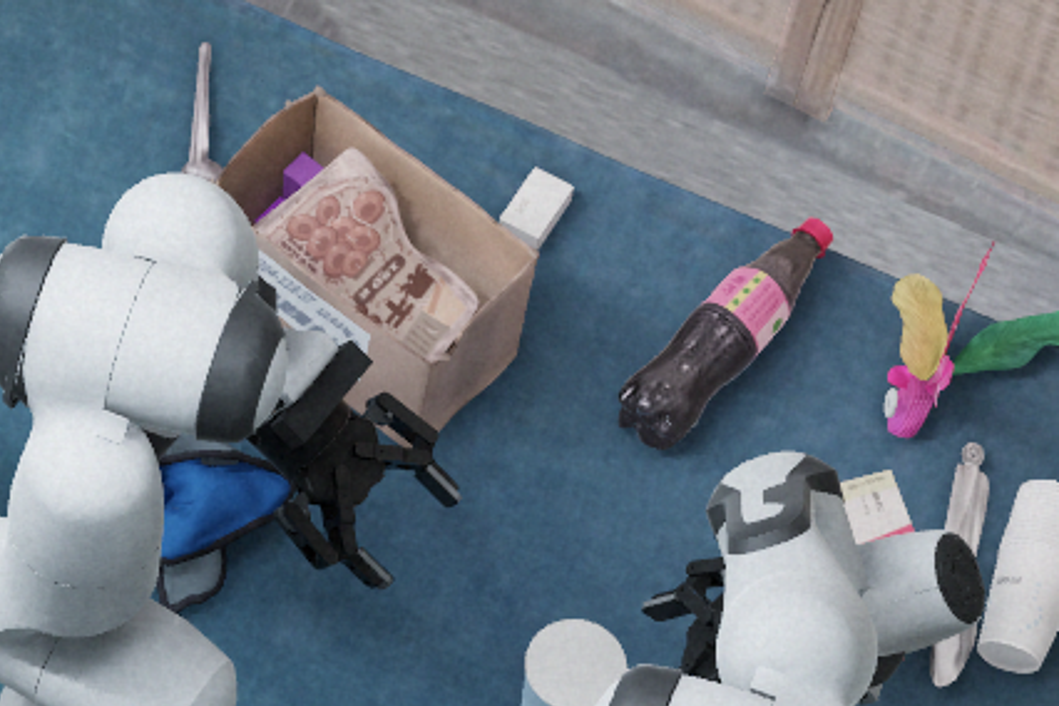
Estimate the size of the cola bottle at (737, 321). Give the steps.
Actual span ≈ 22.6 cm
Edge pixels: (635, 429), (815, 240)
Apparent span = sqrt((815 - 635)^2 + (429 - 240)^2) = 261 px
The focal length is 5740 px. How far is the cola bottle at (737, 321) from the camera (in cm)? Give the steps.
Distance = focal length * actual span / apparent span = 5740 * 22.6 / 261 = 497.0 cm
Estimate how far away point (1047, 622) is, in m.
4.61
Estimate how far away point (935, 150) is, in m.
5.69
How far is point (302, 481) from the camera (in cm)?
445.6
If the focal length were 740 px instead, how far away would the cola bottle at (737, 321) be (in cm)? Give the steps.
Distance = focal length * actual span / apparent span = 740 * 22.6 / 261 = 64.1 cm
